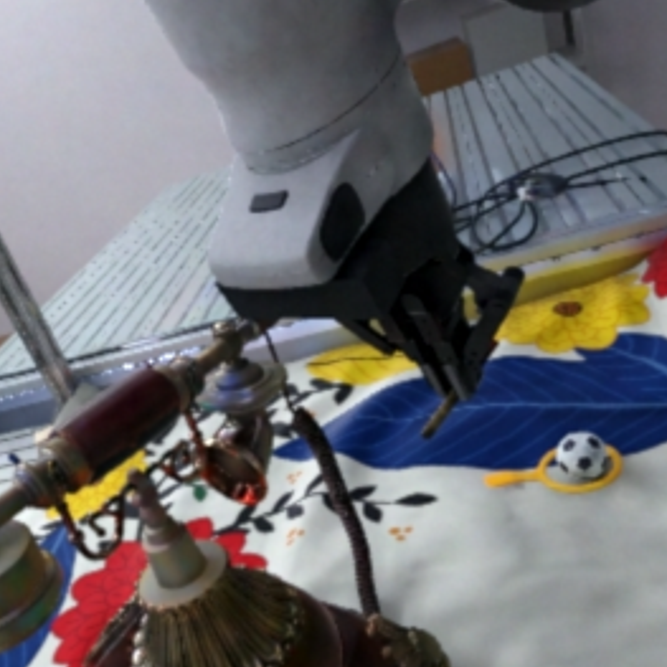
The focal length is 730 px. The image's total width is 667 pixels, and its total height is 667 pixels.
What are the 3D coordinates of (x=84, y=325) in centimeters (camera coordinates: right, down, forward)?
(-40.0, -1.1, 113.9)

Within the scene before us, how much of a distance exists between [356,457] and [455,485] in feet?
0.355

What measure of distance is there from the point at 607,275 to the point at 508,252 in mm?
109

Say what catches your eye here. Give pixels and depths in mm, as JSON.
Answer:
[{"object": "small soccer ball", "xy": [592, 457], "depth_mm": 568}, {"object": "yellow toy magnifying glass", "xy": [508, 475], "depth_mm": 607}]

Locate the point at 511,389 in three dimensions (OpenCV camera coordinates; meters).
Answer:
(0.167, 0.057, 0.724)

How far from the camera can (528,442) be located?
2.110ft

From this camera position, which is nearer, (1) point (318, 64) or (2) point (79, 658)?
(1) point (318, 64)

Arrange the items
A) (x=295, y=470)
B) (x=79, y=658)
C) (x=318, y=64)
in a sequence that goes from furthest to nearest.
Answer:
(x=295, y=470)
(x=79, y=658)
(x=318, y=64)

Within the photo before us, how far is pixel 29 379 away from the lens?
3.255ft

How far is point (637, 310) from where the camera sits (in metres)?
0.775

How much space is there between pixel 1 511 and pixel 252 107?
20.1 centimetres

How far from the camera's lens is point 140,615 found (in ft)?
1.365

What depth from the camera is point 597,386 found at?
2.291 ft

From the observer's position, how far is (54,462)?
0.293m

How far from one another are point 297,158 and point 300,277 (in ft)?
0.176

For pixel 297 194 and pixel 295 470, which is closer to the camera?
pixel 297 194

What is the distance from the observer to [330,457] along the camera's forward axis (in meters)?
0.486

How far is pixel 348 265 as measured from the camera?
32.9 cm
